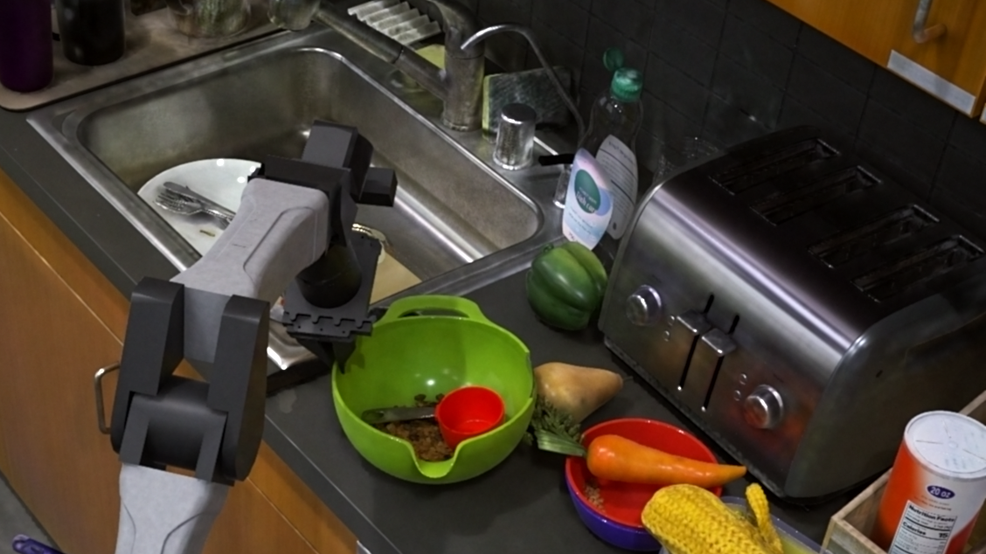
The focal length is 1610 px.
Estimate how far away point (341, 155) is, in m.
1.322
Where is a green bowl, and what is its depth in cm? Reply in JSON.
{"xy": [454, 352], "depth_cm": 155.7}
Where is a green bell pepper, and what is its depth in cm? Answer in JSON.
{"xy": [575, 284], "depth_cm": 161.5}
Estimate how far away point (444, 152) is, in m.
1.938
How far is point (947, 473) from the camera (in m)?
1.270
